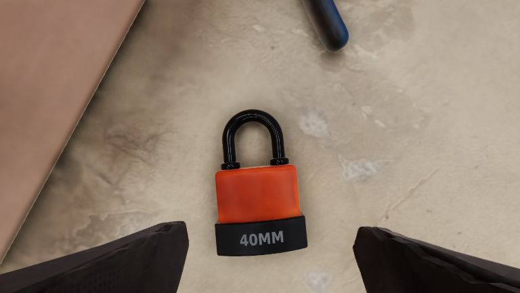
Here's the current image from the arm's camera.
In this image, the surface at [38, 187] sits on the gripper's left.
In this image, the surface at [121, 58] sits on the gripper's left.
In this image, the surface at [187, 48] sits on the gripper's left.
The forward distance from the fingertips along the gripper's axis to the surface at [38, 187] is 0.041m.
The approach depth from the fingertips to the surface at [187, 48] is about 0.091m.
